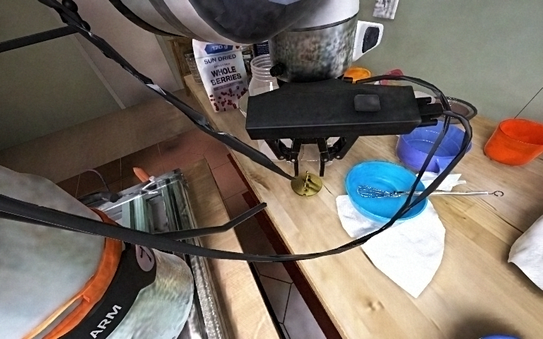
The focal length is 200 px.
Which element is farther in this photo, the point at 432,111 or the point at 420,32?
the point at 420,32

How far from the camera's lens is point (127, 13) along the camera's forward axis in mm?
171

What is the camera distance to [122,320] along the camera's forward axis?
0.630ft

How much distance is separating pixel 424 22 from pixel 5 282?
768mm

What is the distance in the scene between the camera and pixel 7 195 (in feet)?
0.367

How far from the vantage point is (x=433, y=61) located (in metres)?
0.513

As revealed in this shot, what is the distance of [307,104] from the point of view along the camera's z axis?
17.7 centimetres

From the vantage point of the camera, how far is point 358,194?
0.359 meters

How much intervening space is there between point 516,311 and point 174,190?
21.11 inches

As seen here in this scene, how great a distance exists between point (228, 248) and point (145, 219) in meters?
0.170

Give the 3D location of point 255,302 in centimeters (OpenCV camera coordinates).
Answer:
(-2.4, 20.4, 31.4)

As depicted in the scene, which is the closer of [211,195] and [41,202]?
[41,202]

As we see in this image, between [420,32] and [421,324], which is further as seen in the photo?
[420,32]

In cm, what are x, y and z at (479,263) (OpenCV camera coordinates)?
(27.7, 12.5, 27.3)

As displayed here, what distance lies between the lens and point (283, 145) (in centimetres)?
33.6

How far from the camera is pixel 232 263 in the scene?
1.173 ft

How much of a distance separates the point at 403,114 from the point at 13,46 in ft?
2.916
